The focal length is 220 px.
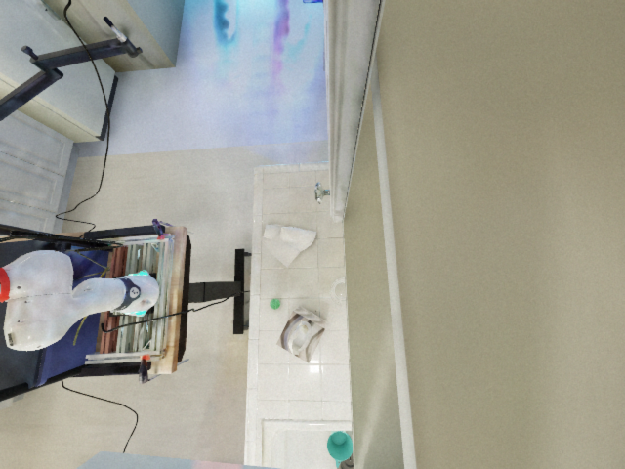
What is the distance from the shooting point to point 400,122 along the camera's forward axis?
0.112m

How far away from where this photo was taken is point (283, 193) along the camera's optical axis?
0.917 m

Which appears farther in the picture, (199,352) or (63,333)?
(199,352)

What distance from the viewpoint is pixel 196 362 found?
1.674 meters

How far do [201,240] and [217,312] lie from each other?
0.606 meters

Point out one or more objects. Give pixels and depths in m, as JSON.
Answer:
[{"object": "cabinet door", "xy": [348, 72], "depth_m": 0.113}, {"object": "white napkin", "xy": [292, 242], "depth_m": 0.862}]

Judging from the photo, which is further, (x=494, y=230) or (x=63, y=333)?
(x=63, y=333)

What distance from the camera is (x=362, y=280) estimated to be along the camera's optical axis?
1.115 ft

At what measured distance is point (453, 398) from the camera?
85mm

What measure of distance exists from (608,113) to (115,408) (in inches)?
103.01

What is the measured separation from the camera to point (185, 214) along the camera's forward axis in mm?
1941

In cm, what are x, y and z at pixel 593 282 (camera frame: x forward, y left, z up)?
(9.0, -11.5, -2.0)

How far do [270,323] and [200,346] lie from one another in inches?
49.08

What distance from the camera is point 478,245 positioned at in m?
0.096

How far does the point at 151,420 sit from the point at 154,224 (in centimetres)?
163.6

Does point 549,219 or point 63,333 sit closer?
point 549,219

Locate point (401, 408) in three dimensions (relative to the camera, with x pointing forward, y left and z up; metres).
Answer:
(0.097, -0.039, -0.077)

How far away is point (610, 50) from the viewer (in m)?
0.112
